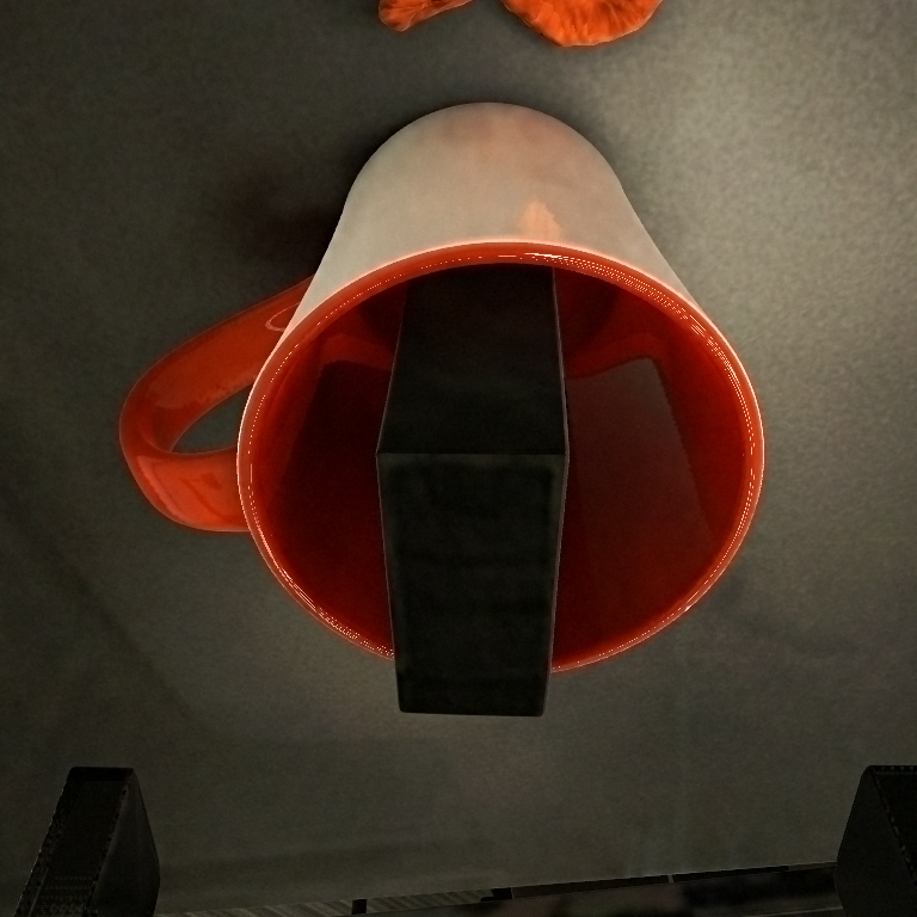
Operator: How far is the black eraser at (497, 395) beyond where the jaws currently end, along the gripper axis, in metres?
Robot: Around 0.047 metres
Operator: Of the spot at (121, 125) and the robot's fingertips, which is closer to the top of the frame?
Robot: The spot at (121, 125)
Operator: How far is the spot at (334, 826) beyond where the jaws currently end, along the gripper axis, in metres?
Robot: Around 0.167 metres
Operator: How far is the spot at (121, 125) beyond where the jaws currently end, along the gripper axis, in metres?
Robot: Around 0.168 metres
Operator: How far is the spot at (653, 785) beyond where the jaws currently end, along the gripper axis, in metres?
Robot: Around 0.167 metres
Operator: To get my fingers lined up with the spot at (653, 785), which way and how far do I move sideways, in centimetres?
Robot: Right 6.6 centimetres
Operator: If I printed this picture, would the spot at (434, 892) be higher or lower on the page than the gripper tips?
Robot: Lower
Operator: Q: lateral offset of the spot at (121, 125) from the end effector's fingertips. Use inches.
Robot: Left 3.4 inches
